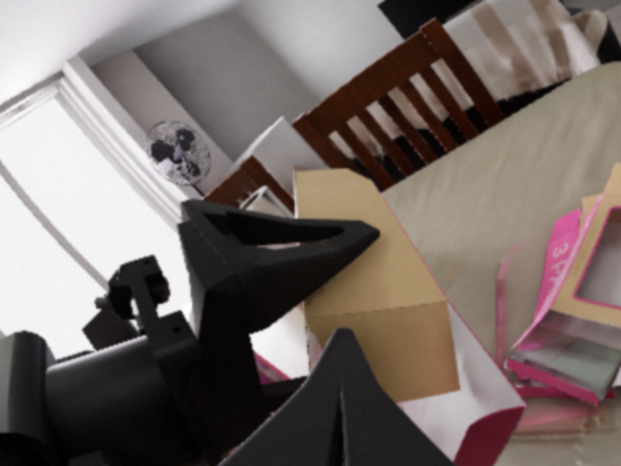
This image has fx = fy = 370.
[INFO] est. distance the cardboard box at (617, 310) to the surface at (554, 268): 12.3 cm
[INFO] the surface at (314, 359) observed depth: 21.4 cm
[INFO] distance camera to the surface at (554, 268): 30.1 cm
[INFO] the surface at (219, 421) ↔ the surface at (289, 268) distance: 5.7 cm
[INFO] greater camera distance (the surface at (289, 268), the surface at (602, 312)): the surface at (602, 312)
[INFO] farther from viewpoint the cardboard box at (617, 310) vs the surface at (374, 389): the cardboard box at (617, 310)
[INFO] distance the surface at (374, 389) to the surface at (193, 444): 8.3 cm
